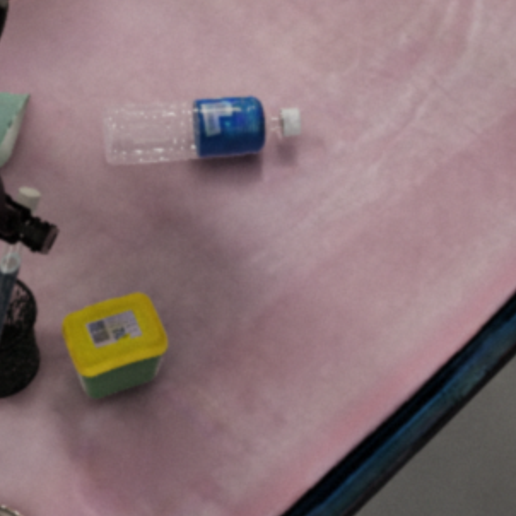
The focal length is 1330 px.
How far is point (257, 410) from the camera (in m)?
1.286
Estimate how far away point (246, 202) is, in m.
1.425
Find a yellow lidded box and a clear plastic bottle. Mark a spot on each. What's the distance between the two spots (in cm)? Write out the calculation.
Yellow lidded box: at (147, 368), depth: about 126.0 cm
Clear plastic bottle: at (137, 139), depth: about 139.4 cm
Offset across the image: about 23.3 cm
Depth offset = 139.4 - 126.0 = 13.4 cm
Distance = sqrt(offset across the image^2 + depth offset^2) = sqrt(23.3^2 + 13.4^2) = 26.9 cm
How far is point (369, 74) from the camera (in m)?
1.542
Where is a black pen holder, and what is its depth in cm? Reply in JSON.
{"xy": [5, 376], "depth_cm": 124.2}
